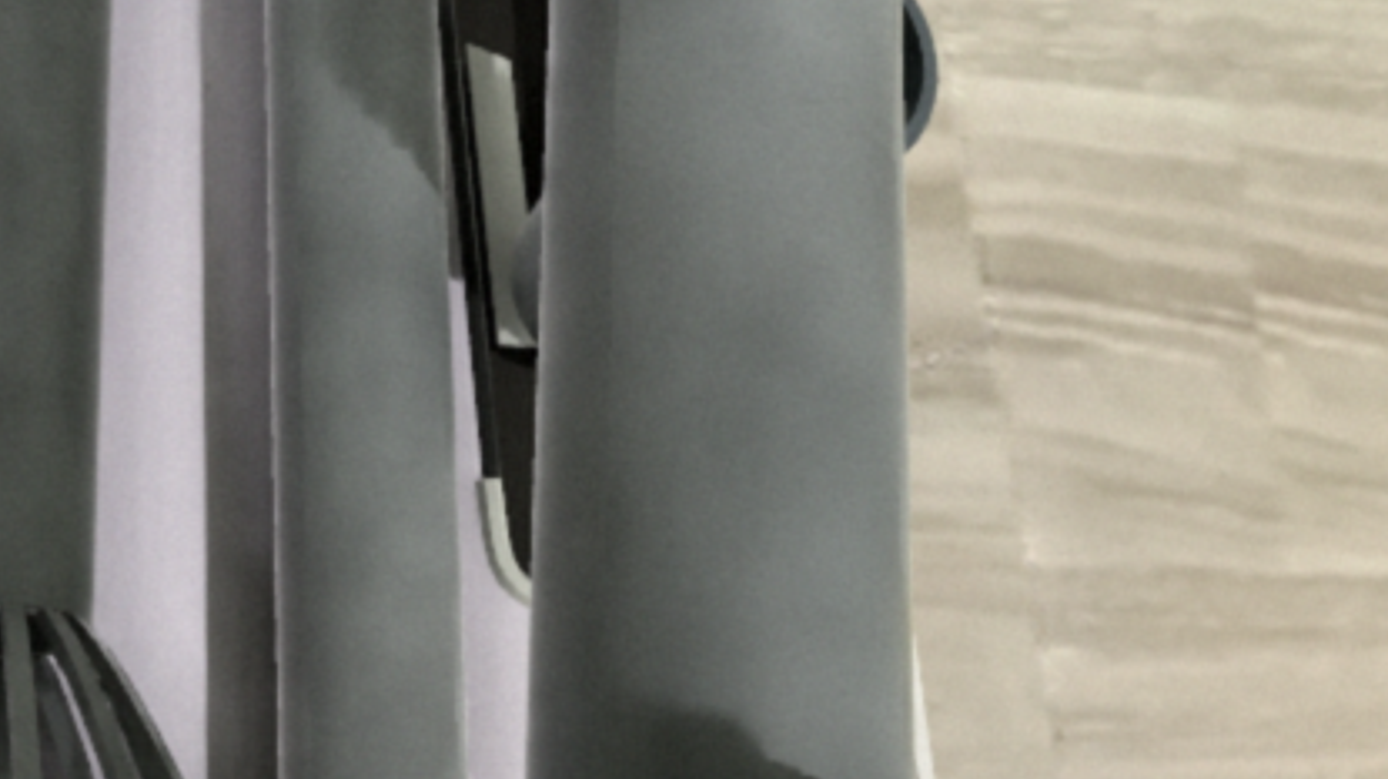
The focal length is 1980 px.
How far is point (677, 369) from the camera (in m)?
0.13
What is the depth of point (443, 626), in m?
0.23
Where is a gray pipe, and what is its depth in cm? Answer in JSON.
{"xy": [349, 650], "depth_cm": 22.5}
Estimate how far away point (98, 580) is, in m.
0.24
